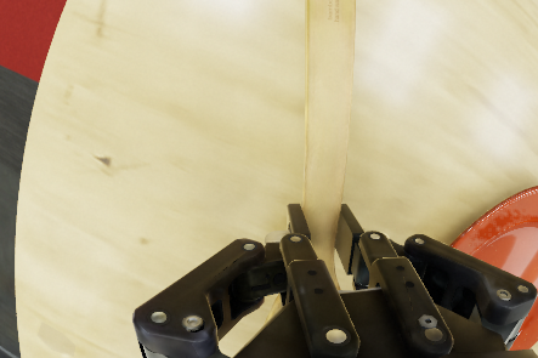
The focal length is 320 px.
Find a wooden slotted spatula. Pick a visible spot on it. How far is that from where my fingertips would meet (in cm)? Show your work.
Where the fingertips would meet: pixel (316, 220), depth: about 17.1 cm
Wooden slotted spatula: pixel (322, 23), depth: about 13.1 cm
Ahead = object depth - fingertip depth = 13.1 - 17.1 = -4.0 cm
Right of the fingertips: about -0.2 cm
Down from the fingertips: about -9.2 cm
Distance = sqrt(ahead^2 + right^2 + down^2) = sqrt((-4.0)^2 + (-0.2)^2 + (-9.2)^2) = 10.0 cm
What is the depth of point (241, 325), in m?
0.256
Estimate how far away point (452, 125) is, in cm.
20.8
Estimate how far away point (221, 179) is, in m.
0.216
